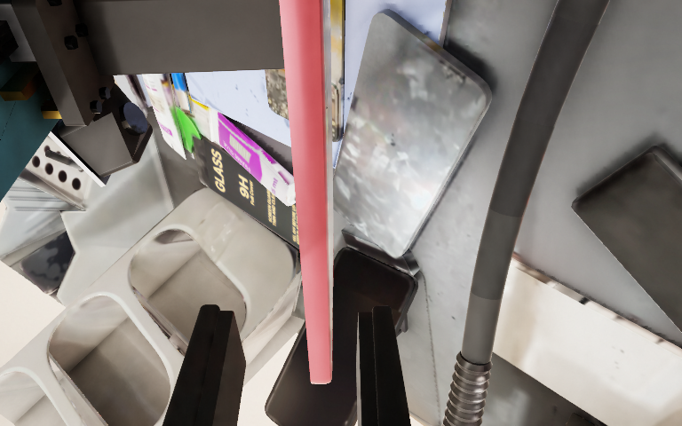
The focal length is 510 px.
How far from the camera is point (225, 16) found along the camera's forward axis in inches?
5.90

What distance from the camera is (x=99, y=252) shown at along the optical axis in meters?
0.584

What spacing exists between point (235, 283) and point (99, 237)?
0.680ft

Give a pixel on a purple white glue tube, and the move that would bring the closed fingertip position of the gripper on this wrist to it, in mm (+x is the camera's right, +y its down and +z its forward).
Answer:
(272, 180), offset (-46, -55, 293)

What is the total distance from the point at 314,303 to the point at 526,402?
0.300 meters

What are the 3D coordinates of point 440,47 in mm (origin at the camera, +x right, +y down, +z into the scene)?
(50, -82, 254)

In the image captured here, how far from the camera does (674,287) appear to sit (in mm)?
238

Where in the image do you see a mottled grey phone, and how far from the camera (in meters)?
(392,178), 0.322 meters

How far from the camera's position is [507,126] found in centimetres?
26.4

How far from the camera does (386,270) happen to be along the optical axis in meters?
0.382

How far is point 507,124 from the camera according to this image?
0.863 feet

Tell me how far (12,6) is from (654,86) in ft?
0.738

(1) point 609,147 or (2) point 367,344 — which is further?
(1) point 609,147

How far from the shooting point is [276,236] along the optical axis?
490 millimetres

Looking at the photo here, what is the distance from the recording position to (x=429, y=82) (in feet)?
0.862

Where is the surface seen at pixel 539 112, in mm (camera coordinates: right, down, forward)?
(80, -41, 206)

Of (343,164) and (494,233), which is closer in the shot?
(494,233)

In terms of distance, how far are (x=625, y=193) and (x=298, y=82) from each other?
0.191 metres

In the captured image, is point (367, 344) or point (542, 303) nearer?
point (367, 344)
